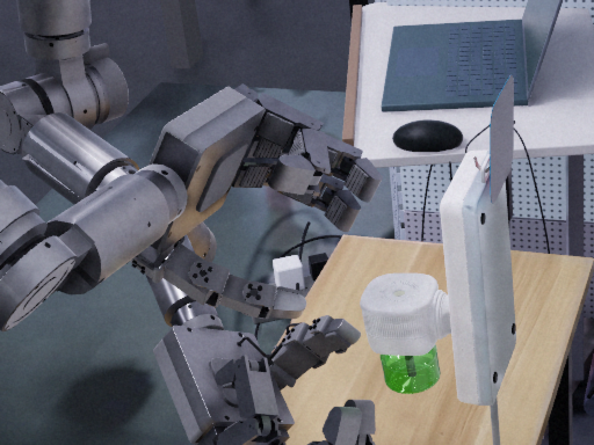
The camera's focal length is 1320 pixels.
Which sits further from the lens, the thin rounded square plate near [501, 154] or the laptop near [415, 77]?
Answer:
laptop
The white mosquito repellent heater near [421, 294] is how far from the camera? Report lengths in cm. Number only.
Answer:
101
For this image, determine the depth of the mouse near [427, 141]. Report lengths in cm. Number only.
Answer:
182
